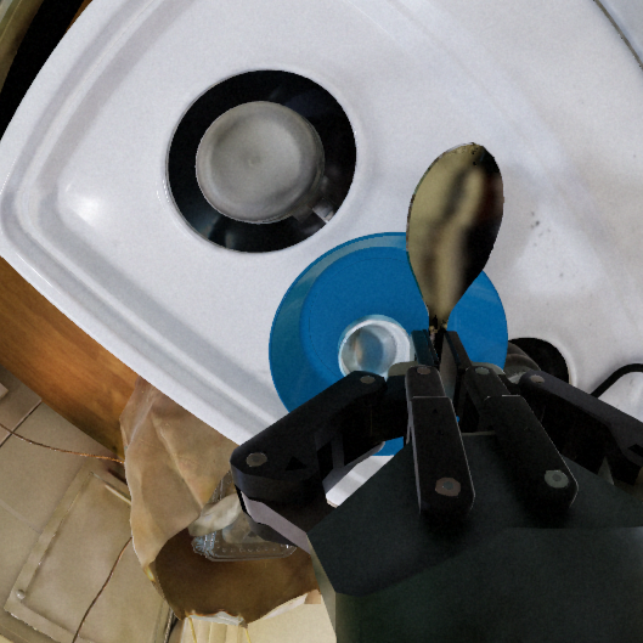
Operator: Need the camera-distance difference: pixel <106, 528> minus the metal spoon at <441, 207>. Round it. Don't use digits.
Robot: Ninety centimetres.
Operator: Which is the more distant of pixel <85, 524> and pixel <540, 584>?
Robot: Pixel <85, 524>.
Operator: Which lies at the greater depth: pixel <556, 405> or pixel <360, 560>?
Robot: Pixel <556, 405>.
